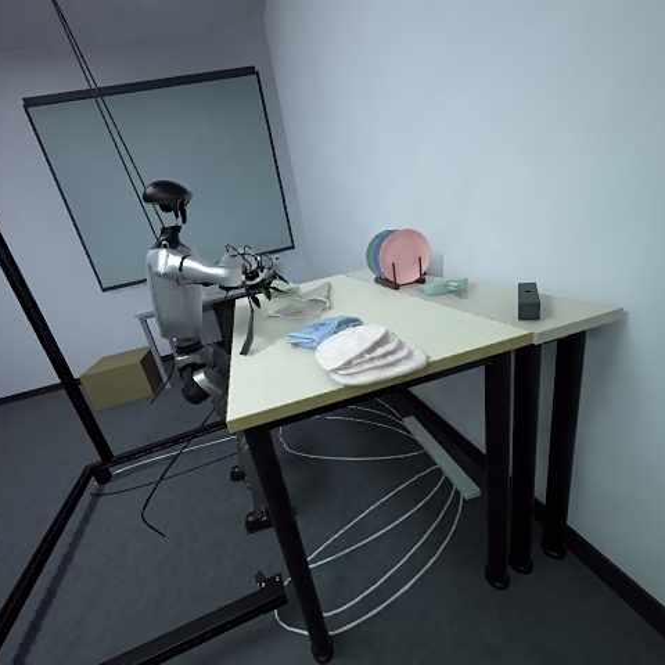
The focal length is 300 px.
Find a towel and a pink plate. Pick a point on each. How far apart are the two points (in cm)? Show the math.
Towel: at (360, 347), depth ≈ 56.6 cm
Pink plate: at (413, 245), depth ≈ 112.2 cm
Difference across the image ≈ 46.8 cm
Depth difference = 112.2 - 56.6 = 55.6 cm
Straight-line distance = sqrt(difference across the image^2 + depth difference^2) = sqrt(46.8^2 + 55.6^2) = 72.7 cm
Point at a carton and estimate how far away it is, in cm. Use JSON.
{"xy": [129, 370], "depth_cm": 246.7}
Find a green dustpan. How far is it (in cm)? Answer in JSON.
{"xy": [438, 286], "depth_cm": 92.3}
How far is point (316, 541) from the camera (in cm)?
108.4
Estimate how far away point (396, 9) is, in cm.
103.1
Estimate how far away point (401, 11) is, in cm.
101.6
